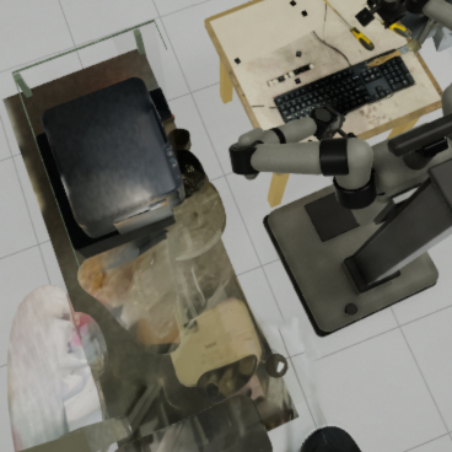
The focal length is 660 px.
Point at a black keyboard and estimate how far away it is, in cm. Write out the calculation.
Position in the image: (378, 86)
Endpoints: (281, 117), (406, 66)
Span in pixels = sqrt((406 - 281)^2 + (117 - 66)^2) = 135 px
Real span: about 43.7 cm
Depth = focal length * real span / span in pixels = 660 * 43.7 / 135 = 213.6 cm
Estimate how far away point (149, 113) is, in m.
2.033
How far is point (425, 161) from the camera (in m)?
1.488
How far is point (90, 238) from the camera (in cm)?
209.0
